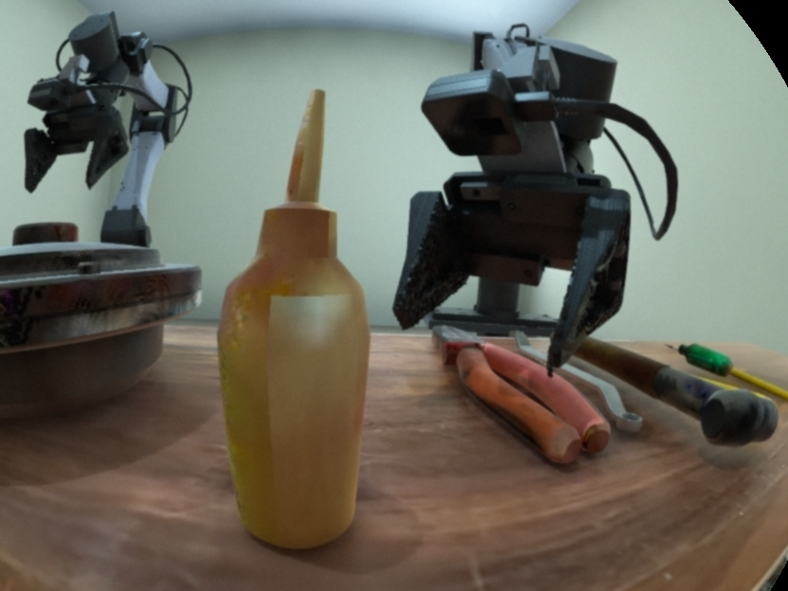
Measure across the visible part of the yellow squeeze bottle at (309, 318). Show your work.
Physical size ≈ 3.3 cm
Endpoints: (218, 324), (367, 315)
Size in the image = √((367 - 218)² + (324 - 315)²) = 149 px
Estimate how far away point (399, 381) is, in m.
0.22
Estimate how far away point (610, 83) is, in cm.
13.2
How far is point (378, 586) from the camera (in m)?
0.07
